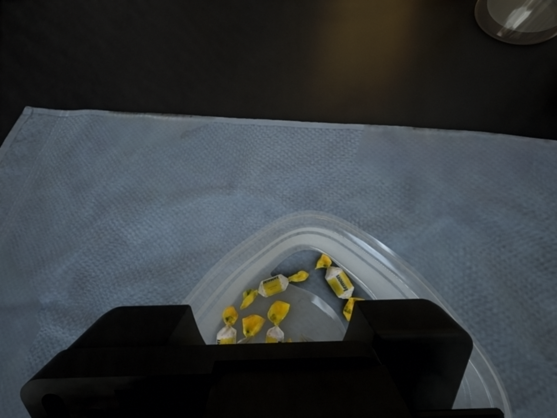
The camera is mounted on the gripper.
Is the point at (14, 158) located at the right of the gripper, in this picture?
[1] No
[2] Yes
[1]
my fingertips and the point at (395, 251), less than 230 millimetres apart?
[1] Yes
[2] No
[1]
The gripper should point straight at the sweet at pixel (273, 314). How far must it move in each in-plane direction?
3 millimetres left, then 2 millimetres up
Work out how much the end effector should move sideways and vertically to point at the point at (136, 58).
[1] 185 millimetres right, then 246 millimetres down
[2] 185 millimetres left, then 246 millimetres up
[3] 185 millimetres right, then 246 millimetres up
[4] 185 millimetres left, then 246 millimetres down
[2]
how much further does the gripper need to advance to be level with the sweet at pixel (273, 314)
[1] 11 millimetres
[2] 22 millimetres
[2]
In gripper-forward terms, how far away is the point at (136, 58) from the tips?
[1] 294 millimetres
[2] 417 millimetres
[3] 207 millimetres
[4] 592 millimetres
[3]
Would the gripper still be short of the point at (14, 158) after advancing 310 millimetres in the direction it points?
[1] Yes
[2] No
[2]
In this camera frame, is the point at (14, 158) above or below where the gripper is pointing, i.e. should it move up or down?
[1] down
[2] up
[2]
